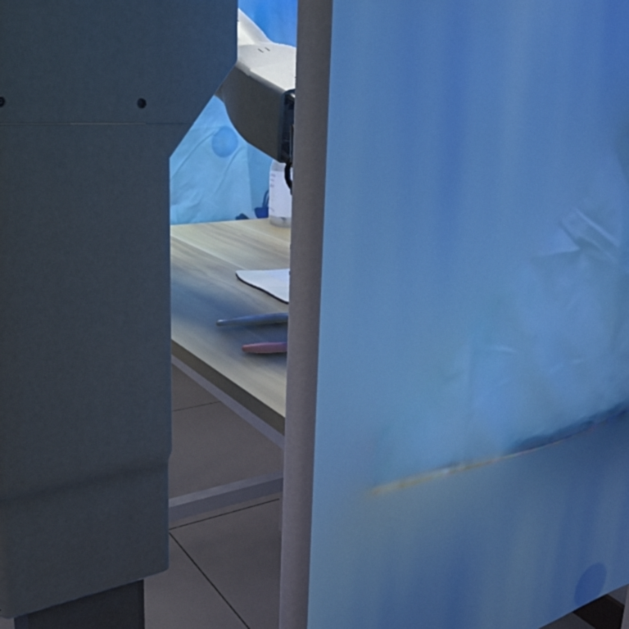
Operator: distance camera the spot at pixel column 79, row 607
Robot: 77 centimetres
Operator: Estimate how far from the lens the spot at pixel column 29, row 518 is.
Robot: 69 centimetres
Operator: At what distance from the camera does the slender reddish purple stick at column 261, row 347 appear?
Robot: 93 centimetres
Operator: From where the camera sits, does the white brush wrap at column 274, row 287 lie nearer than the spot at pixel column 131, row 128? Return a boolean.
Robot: false
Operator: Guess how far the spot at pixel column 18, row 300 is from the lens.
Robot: 63 centimetres
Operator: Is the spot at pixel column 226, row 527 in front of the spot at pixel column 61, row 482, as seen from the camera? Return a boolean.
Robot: false
